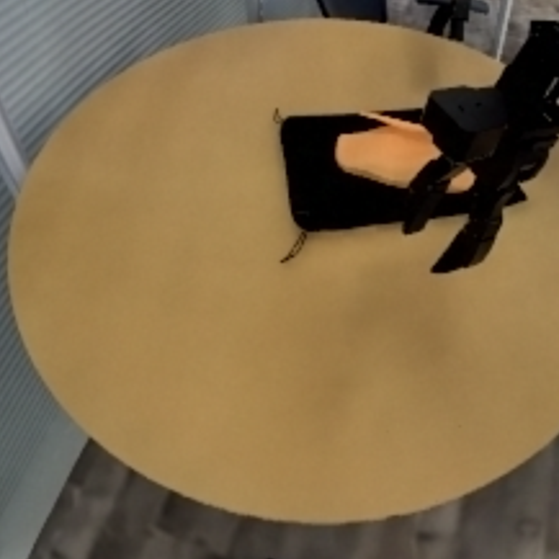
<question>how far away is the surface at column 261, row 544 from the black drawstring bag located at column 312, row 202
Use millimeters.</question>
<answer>863 millimeters</answer>
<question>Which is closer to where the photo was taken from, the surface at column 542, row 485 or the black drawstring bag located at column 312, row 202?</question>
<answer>The black drawstring bag located at column 312, row 202</answer>
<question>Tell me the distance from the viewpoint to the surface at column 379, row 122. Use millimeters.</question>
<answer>728 millimeters</answer>
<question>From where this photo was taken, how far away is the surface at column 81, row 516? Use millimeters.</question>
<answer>1082 millimeters</answer>
